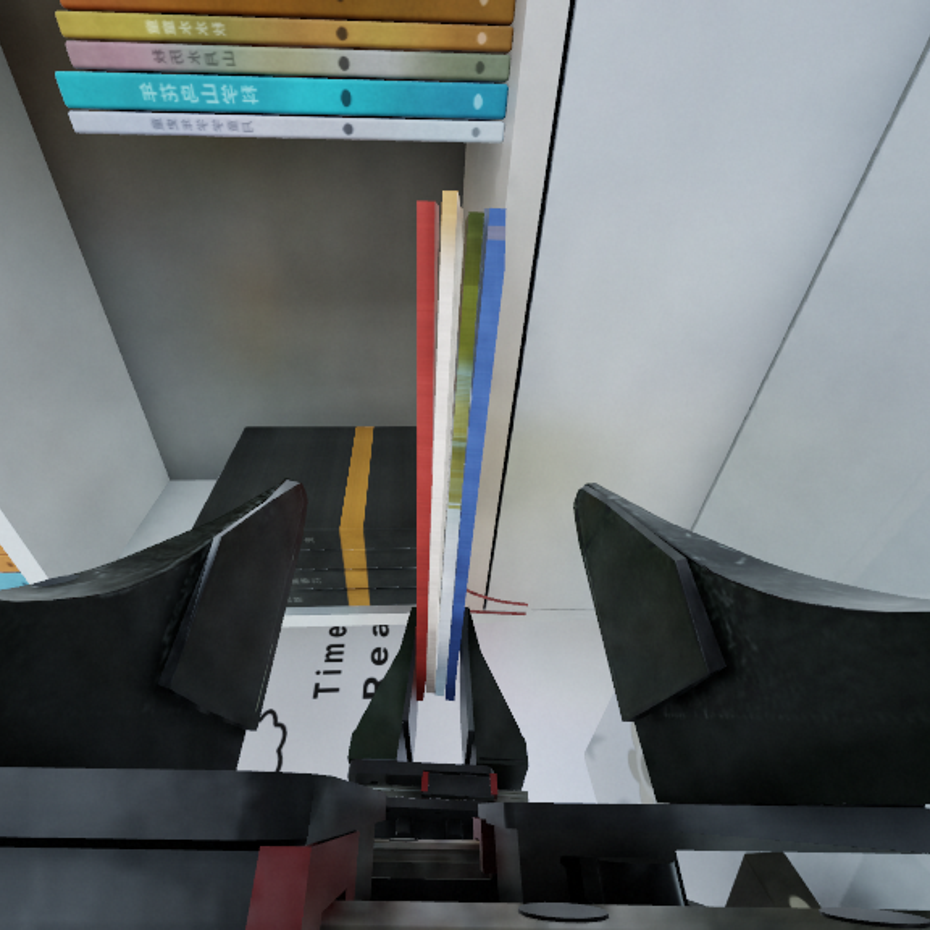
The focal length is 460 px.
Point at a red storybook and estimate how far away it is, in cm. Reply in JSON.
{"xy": [425, 351], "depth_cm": 15.9}
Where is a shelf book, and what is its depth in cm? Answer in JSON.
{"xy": [381, 575], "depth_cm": 41.2}
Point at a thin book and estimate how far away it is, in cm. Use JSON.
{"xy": [464, 339], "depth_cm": 15.9}
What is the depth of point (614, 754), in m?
0.551
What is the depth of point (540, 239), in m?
0.261
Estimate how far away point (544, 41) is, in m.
0.210
